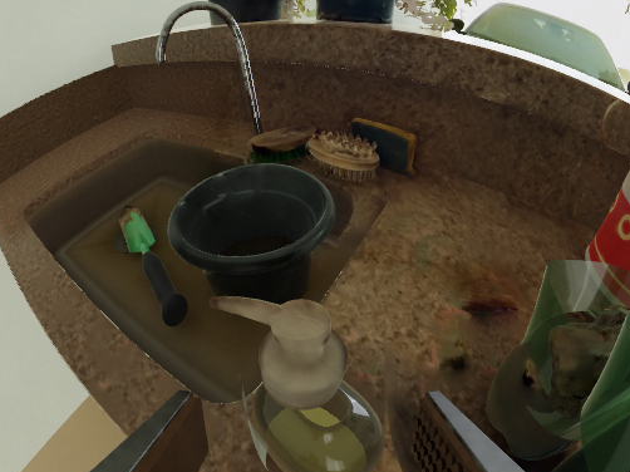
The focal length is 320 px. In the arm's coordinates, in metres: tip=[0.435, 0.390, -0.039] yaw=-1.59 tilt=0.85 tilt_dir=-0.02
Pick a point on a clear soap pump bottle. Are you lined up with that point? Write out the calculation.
Clear soap pump bottle: pixel (336, 463)
Going straight down, the gripper lands at: (309, 441)
Error right in the picture ≈ 0.011 m
Error up in the picture ≈ -0.009 m
Picture right, in the arm's axes = (cos(yaw), sin(yaw)) = (cos(-1.59), sin(-1.59)) = (-0.019, -1.000)
Picture up, in the arm's axes = (-sin(yaw), cos(yaw)) = (1.000, -0.019)
Move = error right * picture right + error up * picture up = 0.011 * (-0.019, -1.000) + (-0.009) * (1.000, -0.019) = (-0.009, -0.011) m
Goal = tip + move = (0.435, 0.390) + (-0.009, -0.011) = (0.426, 0.379) m
Distance to move = sqrt((-0.009)^2 + (-0.011)^2) = 0.014 m
Lined up (within 0.02 m)? 0.014 < 0.02, so yes
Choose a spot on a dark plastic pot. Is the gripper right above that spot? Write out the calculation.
Dark plastic pot: pixel (246, 206)
Going straight down, the gripper lands at: (309, 441)
Error right in the picture ≈ -0.095 m
Error up in the picture ≈ 0.357 m
Picture right, in the arm's axes = (cos(yaw), sin(yaw)) = (cos(-1.59), sin(-1.59)) = (-0.019, -1.000)
Picture up, in the arm's axes = (-sin(yaw), cos(yaw)) = (1.000, -0.019)
Move = error right * picture right + error up * picture up = -0.095 * (-0.019, -1.000) + 0.357 * (1.000, -0.019) = (0.359, 0.088) m
Goal = tip + move = (0.435, 0.390) + (0.359, 0.088) = (0.794, 0.478) m
Distance to move = sqrt(0.359^2 + 0.088^2) = 0.370 m
Lined up (within 0.02 m)? 0.370 >= 0.02, so no
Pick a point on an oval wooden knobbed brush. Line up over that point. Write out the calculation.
Oval wooden knobbed brush: pixel (339, 157)
Going straight down, the gripper lands at: (309, 441)
Error right in the picture ≈ 0.043 m
Error up in the picture ≈ 0.379 m
Picture right, in the arm's axes = (cos(yaw), sin(yaw)) = (cos(-1.59), sin(-1.59)) = (-0.019, -1.000)
Picture up, in the arm's axes = (-sin(yaw), cos(yaw)) = (1.000, -0.019)
Move = error right * picture right + error up * picture up = 0.043 * (-0.019, -1.000) + 0.379 * (1.000, -0.019) = (0.378, -0.050) m
Goal = tip + move = (0.435, 0.390) + (0.378, -0.050) = (0.813, 0.340) m
Distance to move = sqrt(0.378^2 + (-0.050)^2) = 0.381 m
Lined up to begin with (within 0.02 m)? 0.381 >= 0.02, so no
